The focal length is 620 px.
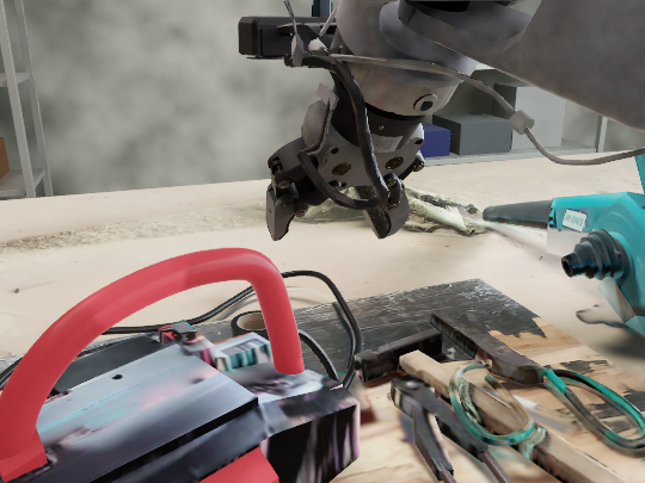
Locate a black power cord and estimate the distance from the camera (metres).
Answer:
[339, 297], 0.630 metres

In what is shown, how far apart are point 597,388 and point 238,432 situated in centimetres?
31.1

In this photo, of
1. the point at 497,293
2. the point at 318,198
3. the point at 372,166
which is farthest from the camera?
the point at 497,293

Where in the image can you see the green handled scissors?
[493,355]

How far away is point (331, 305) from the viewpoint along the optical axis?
0.655 m

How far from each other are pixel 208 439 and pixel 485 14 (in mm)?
253

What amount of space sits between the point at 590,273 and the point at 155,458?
0.446 metres

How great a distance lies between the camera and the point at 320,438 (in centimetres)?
37.3

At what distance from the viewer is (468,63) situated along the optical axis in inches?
12.76

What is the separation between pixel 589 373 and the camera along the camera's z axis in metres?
0.527

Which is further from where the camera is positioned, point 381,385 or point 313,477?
point 381,385

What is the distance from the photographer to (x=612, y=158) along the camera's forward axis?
26.3 cm

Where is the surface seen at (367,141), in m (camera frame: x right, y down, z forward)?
(0.021, -0.047, 0.289)

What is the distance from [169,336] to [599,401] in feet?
1.092

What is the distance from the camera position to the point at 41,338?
0.956 feet

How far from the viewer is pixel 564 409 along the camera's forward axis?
479 mm

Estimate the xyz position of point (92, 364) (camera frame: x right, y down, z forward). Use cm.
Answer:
(-14.4, 7.7, 38.6)

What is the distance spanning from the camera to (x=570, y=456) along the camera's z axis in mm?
406
